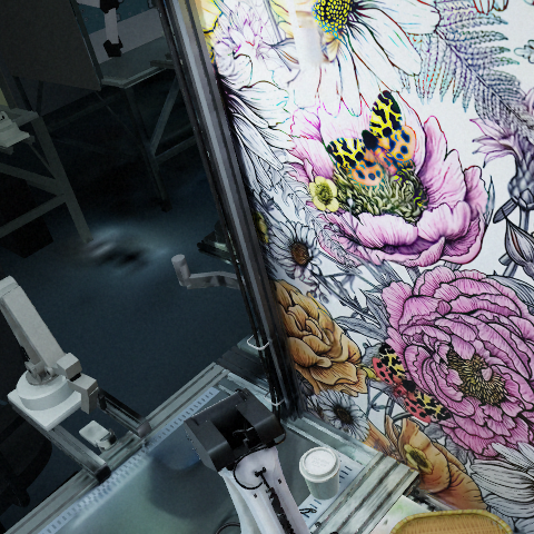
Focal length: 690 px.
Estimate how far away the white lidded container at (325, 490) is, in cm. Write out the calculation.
Actual size ≈ 5.2 cm
Opposite edges: (310, 490), (339, 484)
Apparent size = √((339 - 310)² + (490 - 484)²) = 30 px
Depth = focal length · actual size / apparent size = 690 · 5.2 / 30 = 119.6 cm
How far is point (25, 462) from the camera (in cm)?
186.5
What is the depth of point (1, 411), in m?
1.724
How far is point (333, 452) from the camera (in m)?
1.209
